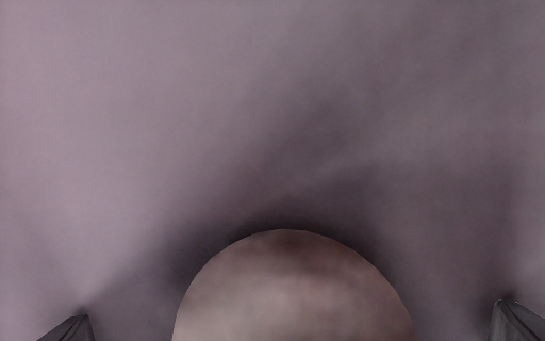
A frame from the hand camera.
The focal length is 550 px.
1. Let me know the depth of the point at column 308, row 299. (in centimetres) Leave out the unit.
7.3
2. Where along the depth axis is the point at column 339, row 305, counting from the camera, in centimetres? Leave out the unit.
7.3
3. Checking: how far is the point at column 256, row 279 from my camera right now, in centimetres? Leave out the unit.
7.5
